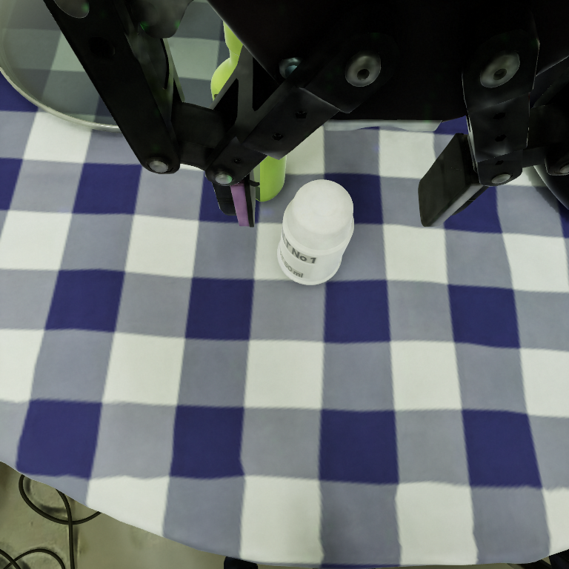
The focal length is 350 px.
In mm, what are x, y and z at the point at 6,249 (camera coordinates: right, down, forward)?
(-186, -24, 237)

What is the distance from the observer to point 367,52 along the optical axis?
0.204 ft

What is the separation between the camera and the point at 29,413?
209 millimetres

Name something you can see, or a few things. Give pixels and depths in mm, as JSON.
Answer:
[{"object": "white bottle", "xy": [316, 241], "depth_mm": 181}]

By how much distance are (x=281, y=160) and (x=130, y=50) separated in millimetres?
156

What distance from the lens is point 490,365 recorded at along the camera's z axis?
0.227 meters

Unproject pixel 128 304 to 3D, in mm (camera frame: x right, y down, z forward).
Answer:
(-101, 13, 229)

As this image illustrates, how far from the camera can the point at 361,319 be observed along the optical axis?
23.2 centimetres

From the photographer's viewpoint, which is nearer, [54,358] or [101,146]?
[54,358]

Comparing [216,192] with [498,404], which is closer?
[216,192]

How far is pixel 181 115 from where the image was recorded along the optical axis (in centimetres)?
10.4

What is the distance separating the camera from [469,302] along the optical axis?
9.38 inches

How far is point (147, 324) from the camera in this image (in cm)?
22.6

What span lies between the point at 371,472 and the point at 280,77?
0.208 metres

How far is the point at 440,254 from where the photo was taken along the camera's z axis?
9.74 inches

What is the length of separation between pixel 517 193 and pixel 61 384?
0.338 m

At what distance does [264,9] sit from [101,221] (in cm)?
21.9

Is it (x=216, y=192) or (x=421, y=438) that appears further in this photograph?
(x=421, y=438)
